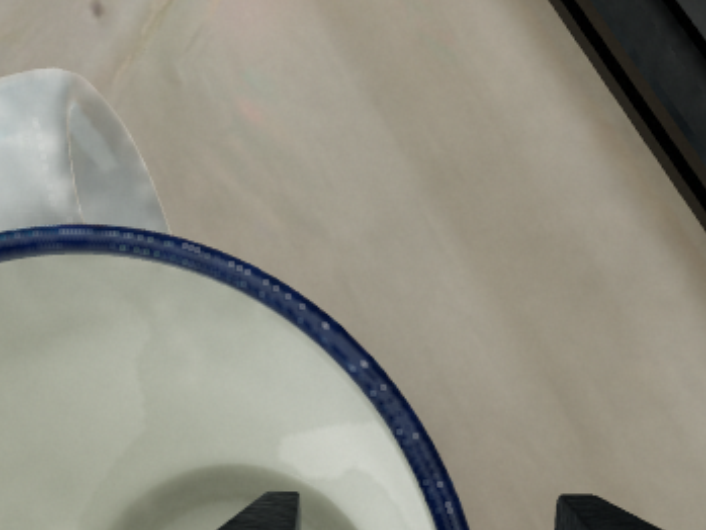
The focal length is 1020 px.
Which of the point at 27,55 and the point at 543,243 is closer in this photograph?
the point at 543,243

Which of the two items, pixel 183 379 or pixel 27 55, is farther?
pixel 27 55

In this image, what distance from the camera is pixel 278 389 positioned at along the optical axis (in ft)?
0.426

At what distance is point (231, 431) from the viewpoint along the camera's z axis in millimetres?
167

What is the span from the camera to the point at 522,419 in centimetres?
19.9

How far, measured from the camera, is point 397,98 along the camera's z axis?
0.729 feet

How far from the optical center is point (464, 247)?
0.211m

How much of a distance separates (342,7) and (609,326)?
9.2 centimetres

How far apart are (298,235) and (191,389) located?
7.3 cm

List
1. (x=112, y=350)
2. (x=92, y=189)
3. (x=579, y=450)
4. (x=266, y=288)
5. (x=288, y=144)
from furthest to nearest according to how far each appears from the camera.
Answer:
1. (x=288, y=144)
2. (x=579, y=450)
3. (x=92, y=189)
4. (x=112, y=350)
5. (x=266, y=288)

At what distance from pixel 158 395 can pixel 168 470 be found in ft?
0.129

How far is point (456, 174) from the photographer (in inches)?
8.49

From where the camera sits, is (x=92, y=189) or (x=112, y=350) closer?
(x=112, y=350)

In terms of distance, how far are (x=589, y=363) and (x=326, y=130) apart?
73mm

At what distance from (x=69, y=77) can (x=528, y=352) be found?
0.111 meters

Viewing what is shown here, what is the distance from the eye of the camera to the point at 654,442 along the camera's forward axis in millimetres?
195

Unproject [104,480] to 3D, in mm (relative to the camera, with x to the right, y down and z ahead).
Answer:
(-43, 37, 173)

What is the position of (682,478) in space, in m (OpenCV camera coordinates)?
(0.061, 0.040, 0.193)

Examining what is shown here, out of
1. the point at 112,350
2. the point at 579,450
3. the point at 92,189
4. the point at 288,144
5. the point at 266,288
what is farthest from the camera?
the point at 288,144

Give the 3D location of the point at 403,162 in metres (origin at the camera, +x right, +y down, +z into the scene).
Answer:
(0.011, -0.022, 0.218)

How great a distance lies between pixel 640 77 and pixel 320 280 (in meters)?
0.073

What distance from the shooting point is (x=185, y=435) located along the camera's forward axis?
6.70 inches

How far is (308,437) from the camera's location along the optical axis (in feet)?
0.485
